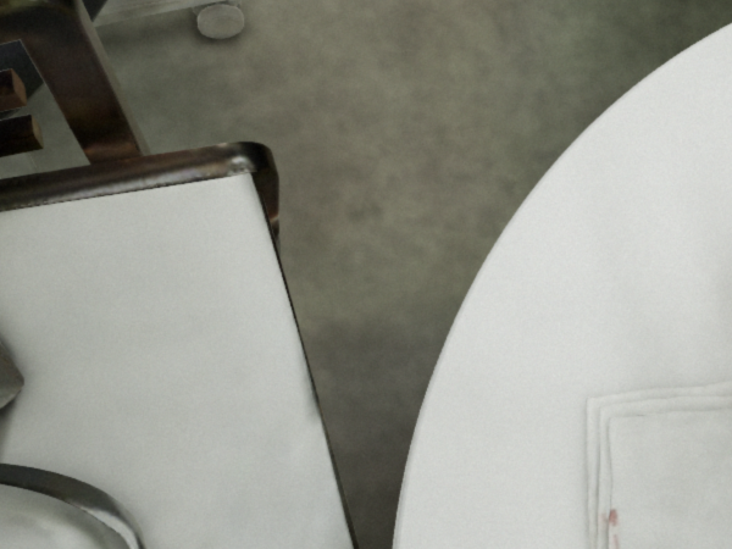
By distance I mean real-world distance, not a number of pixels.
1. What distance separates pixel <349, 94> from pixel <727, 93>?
0.86 m.
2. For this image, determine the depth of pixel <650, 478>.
0.78 m.
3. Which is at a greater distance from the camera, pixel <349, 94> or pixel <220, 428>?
Pixel <349, 94>.
